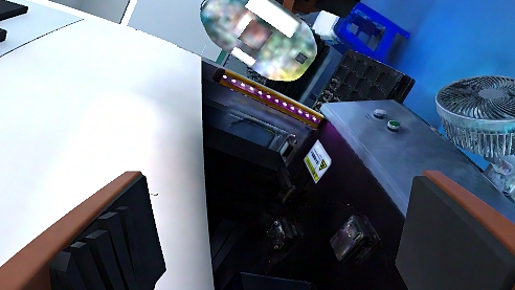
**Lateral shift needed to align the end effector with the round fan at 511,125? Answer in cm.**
31.9cm right, approximately.

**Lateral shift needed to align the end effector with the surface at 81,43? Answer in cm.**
26.8cm left, approximately.

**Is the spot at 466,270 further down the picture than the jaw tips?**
Yes.

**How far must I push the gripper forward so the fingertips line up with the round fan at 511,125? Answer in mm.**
It's 254mm.

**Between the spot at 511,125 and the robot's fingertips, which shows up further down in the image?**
The robot's fingertips are further down in the image.

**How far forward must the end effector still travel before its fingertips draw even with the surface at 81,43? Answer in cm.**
Around 30.2cm to go.

